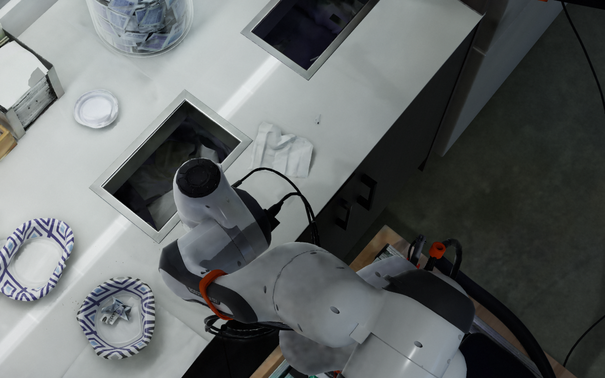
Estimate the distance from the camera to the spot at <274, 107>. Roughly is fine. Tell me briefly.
Estimated at 6 ft.
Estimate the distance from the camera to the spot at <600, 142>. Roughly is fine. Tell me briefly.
Estimated at 9 ft.
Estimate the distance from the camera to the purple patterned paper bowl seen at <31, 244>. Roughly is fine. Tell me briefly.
Estimated at 6 ft.
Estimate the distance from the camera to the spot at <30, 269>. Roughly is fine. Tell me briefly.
Estimated at 6 ft.
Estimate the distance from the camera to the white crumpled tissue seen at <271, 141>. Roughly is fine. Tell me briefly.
Estimated at 6 ft.
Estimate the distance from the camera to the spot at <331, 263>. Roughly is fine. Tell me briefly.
Estimated at 4 ft.
